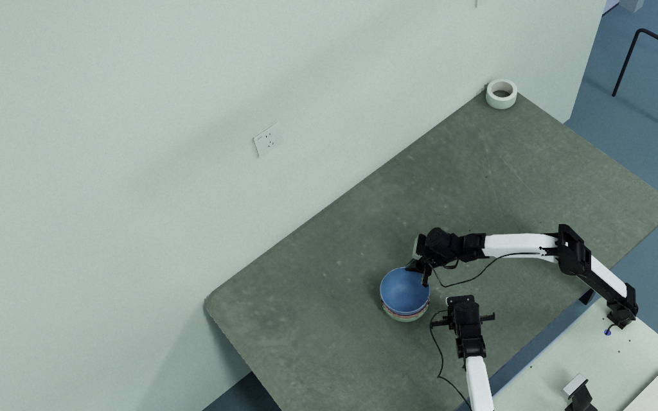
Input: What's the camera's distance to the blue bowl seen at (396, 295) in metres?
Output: 1.98 m.
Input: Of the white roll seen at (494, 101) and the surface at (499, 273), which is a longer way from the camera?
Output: The white roll seen at (494, 101).
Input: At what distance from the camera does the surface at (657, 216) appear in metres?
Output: 2.09 m.
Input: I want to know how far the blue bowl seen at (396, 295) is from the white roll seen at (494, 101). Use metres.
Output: 0.85 m.
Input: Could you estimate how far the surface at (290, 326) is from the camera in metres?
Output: 2.02 m.
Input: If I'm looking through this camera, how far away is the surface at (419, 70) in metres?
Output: 2.07 m.
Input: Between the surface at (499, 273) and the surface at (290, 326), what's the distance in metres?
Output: 0.67 m.
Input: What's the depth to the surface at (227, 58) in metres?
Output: 1.50 m.
